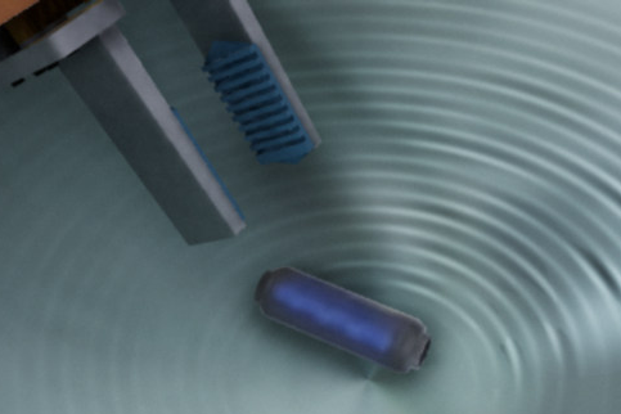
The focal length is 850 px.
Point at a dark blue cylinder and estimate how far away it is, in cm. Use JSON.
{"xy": [310, 305], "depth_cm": 31.4}
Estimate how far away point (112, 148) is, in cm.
33.5
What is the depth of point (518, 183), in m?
0.351
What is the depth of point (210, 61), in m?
0.289
